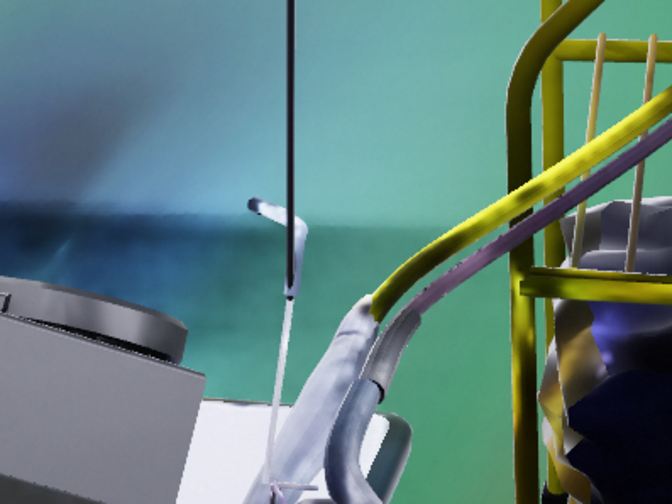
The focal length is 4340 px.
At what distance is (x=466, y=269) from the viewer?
233.5cm

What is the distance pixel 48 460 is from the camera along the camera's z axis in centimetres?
178.2

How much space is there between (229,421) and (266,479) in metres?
0.436

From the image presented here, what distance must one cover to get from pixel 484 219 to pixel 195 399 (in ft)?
1.873

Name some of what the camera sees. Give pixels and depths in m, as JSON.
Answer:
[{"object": "grey steam hose", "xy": [361, 327], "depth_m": 2.275}]

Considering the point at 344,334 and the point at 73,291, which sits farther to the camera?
the point at 344,334

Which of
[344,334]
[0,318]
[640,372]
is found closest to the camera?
[0,318]

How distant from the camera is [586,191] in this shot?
7.801 ft

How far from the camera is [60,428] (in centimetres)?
178.5

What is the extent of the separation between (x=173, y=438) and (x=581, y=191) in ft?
2.006

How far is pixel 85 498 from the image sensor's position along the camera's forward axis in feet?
5.880

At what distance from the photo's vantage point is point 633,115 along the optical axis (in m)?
2.397

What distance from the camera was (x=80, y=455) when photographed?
1.789 meters

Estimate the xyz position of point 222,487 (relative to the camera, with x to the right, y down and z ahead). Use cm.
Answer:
(-6.5, 13.5, 248.8)

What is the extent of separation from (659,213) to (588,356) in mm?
254

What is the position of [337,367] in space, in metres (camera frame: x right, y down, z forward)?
(0.001, 0.060, 2.247)

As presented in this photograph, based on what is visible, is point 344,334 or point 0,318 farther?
point 344,334

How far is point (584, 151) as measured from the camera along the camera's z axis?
2390mm
